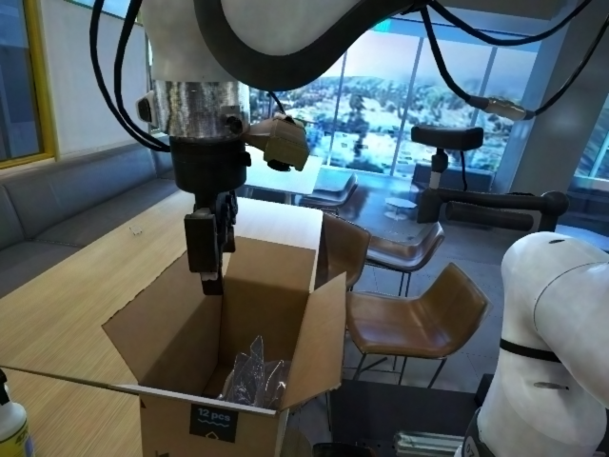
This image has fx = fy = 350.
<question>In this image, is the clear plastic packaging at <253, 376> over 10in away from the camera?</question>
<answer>yes</answer>
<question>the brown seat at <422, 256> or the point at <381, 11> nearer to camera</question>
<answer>point at <381, 11></answer>
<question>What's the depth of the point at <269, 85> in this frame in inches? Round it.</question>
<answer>9</answer>
